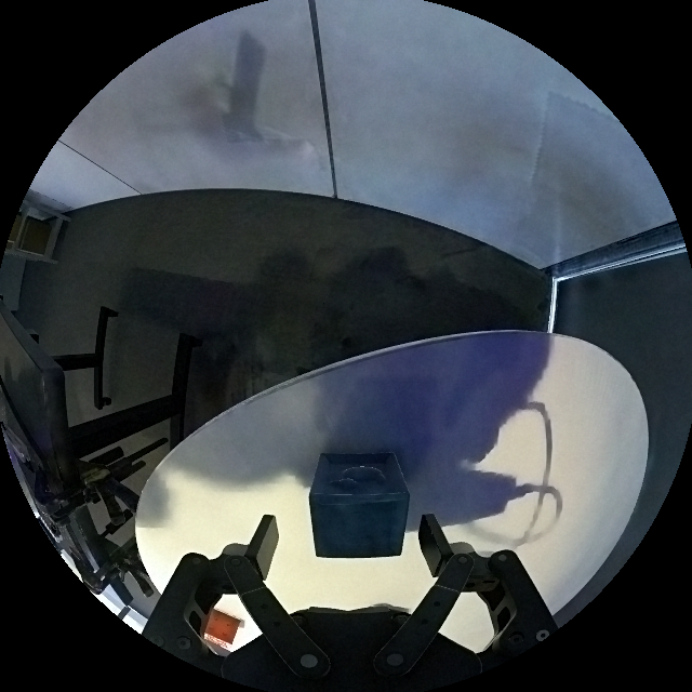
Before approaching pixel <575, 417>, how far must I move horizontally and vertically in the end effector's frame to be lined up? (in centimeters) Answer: Move 22.7 cm right and 3.4 cm up.
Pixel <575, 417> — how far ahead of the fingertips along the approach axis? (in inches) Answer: Something like 1.3 in.
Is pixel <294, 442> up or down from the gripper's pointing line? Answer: Shift up.
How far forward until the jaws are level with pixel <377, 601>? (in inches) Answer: Roughly 1.6 in.
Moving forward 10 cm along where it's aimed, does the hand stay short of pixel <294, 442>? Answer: No
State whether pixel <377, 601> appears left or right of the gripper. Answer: Right, that's it.
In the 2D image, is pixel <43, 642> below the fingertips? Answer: Yes.
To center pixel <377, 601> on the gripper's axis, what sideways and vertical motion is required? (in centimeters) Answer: Go 3.5 cm right and 19.0 cm down.
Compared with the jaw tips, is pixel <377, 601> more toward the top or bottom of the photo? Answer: Pixel <377, 601> is closer to the bottom edge than the jaw tips.
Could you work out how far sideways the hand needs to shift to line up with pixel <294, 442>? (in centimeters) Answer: 3.9 cm left, approximately.
